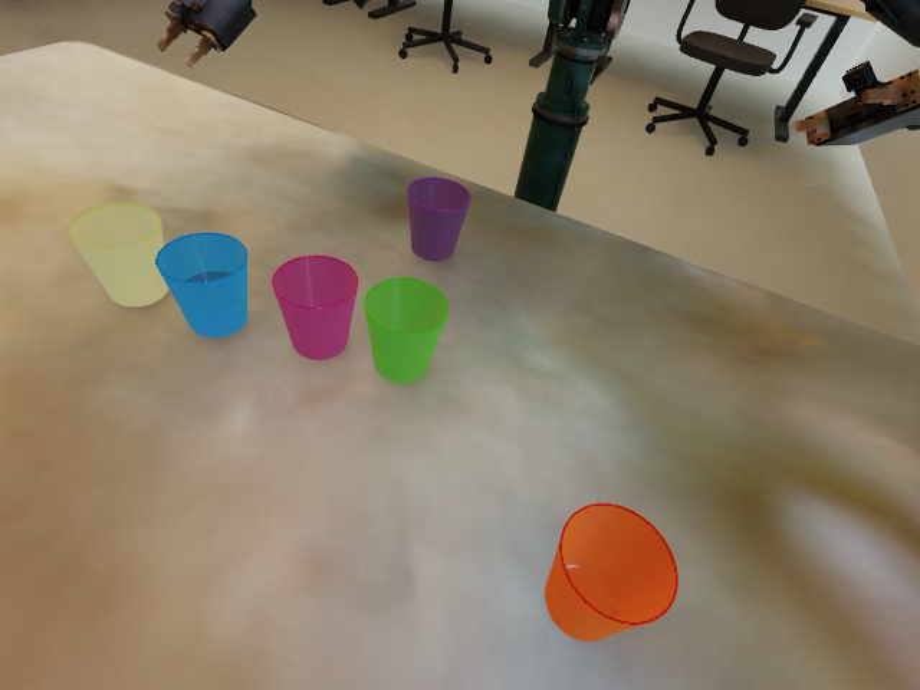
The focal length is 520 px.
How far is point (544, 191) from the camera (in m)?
1.387
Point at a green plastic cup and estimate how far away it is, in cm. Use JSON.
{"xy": [398, 341], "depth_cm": 46.2}
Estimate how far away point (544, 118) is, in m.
1.258
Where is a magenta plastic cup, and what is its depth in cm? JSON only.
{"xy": [308, 315], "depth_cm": 46.6}
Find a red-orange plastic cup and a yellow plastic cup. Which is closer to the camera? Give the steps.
Red-orange plastic cup: at (597, 565), depth ≈ 40.8 cm
Yellow plastic cup: at (120, 256), depth ≈ 48.4 cm
Comparison: 40.8 < 48.4
Closer: red-orange plastic cup
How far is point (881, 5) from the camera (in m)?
0.863
